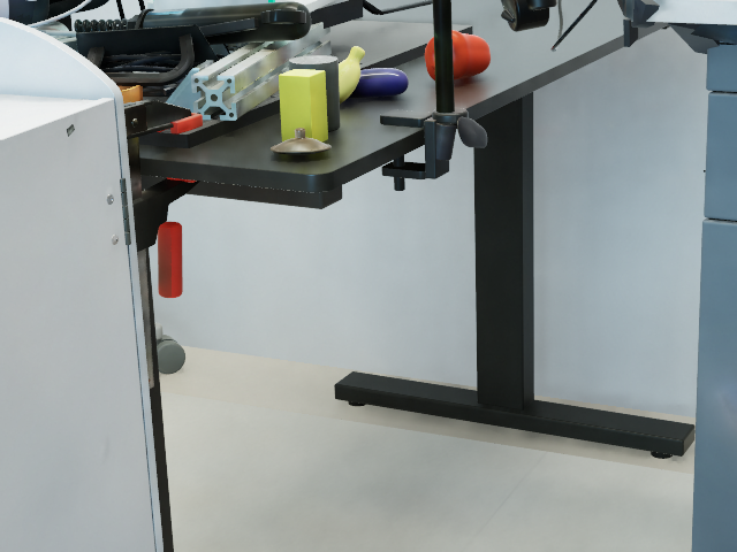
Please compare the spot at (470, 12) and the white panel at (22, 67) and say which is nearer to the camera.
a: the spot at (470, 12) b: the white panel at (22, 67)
b
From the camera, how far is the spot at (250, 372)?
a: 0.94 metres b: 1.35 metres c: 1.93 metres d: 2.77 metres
d
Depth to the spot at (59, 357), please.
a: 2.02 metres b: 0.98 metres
b
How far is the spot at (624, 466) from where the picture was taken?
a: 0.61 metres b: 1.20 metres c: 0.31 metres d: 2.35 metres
d
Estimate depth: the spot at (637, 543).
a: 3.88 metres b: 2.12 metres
b
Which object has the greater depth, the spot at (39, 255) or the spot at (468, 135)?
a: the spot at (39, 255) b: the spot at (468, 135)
b
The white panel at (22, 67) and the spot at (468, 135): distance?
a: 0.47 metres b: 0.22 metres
a
